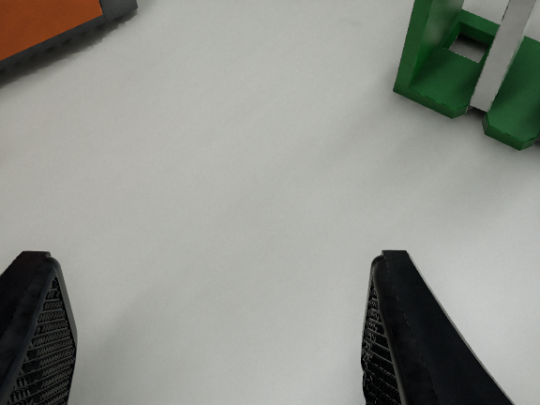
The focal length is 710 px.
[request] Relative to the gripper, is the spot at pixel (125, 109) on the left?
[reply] Yep.
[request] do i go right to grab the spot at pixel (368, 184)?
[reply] Yep.
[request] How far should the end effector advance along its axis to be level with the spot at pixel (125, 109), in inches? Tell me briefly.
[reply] 2.8 inches along the approach axis.
